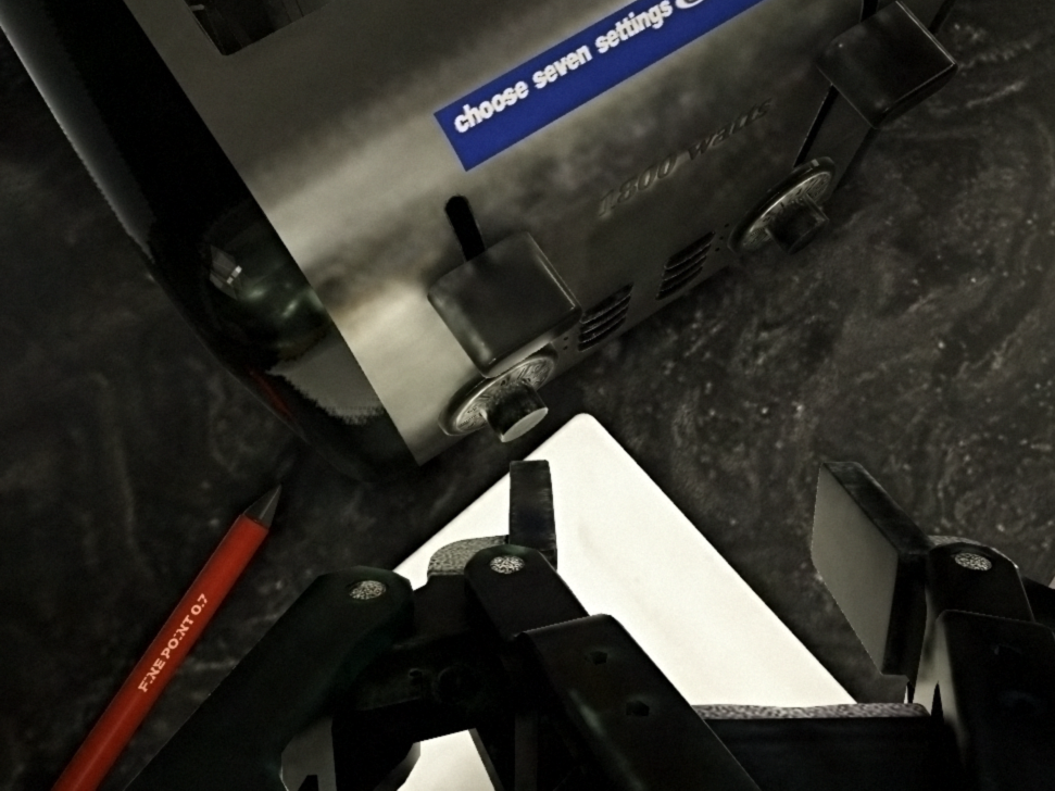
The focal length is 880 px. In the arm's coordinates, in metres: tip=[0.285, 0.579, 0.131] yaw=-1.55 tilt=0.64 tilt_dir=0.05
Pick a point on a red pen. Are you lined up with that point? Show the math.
Red pen: pixel (122, 729)
Spot straight below the gripper: (612, 593)
Error right in the picture ≈ -0.186 m
Error up in the picture ≈ -0.049 m
Picture right, in the arm's axes = (cos(yaw), sin(yaw)) = (cos(-1.55), sin(-1.55)) = (0.021, -1.000)
Picture up, in the arm's axes = (-sin(yaw), cos(yaw)) = (1.000, 0.021)
Move = error right × picture right + error up × picture up = -0.186 × (0.021, -1.000) + (-0.049) × (1.000, 0.021) = (-0.053, 0.185) m
Target = tip + move = (0.285, 0.579) + (-0.053, 0.185) = (0.232, 0.764) m
Distance to move = √((-0.053)² + 0.185²) = 0.192 m
Lined up (within 0.02 m)? 0.192 ≥ 0.02, so no
